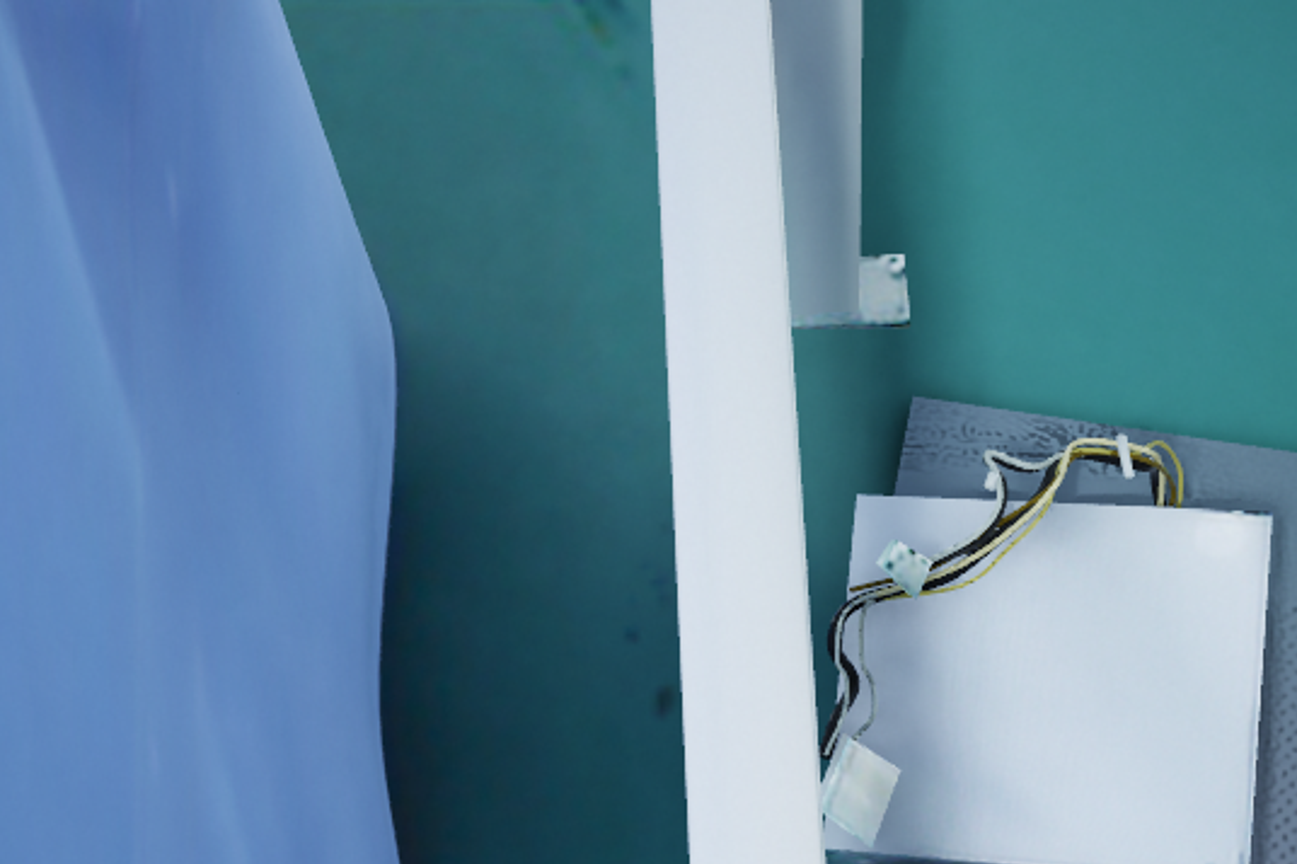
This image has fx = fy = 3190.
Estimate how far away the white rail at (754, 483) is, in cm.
77.9
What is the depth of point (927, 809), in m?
1.118
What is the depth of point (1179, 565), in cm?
115.0
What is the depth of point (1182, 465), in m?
1.261
